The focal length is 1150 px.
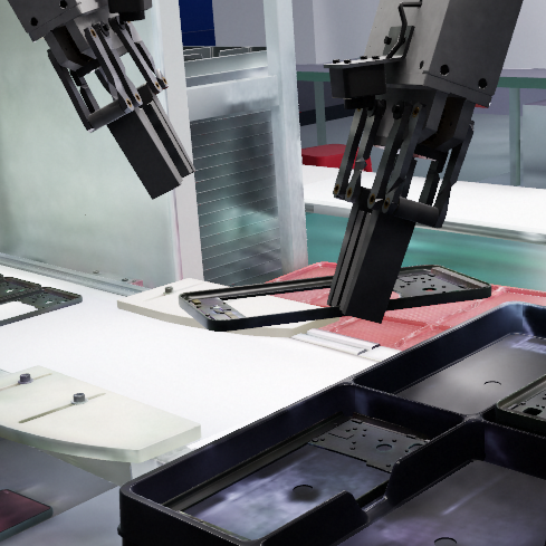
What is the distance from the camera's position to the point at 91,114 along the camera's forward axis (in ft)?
2.453

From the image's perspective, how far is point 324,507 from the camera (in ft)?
1.781

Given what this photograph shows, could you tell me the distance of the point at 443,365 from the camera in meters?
0.755

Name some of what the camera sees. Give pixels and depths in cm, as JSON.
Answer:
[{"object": "cream guide plate", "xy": [10, 414], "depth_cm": 93.6}]

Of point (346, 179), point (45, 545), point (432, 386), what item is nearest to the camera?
point (346, 179)

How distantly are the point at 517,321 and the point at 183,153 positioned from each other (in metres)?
0.262

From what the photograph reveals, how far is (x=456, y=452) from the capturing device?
614mm

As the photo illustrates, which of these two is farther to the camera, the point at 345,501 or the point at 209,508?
the point at 209,508

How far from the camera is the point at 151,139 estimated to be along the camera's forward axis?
76.6 cm

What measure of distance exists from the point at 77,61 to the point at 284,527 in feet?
1.195

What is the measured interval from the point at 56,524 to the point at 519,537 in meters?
0.576

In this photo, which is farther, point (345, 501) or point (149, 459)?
point (149, 459)

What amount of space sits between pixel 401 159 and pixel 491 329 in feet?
0.780

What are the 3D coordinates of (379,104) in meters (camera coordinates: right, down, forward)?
(0.058, -0.093, 0.637)

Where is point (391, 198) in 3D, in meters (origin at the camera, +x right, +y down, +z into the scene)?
(0.061, -0.038, 0.592)

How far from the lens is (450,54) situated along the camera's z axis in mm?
582

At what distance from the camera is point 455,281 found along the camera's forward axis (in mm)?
699

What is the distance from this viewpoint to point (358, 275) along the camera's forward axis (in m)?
0.619
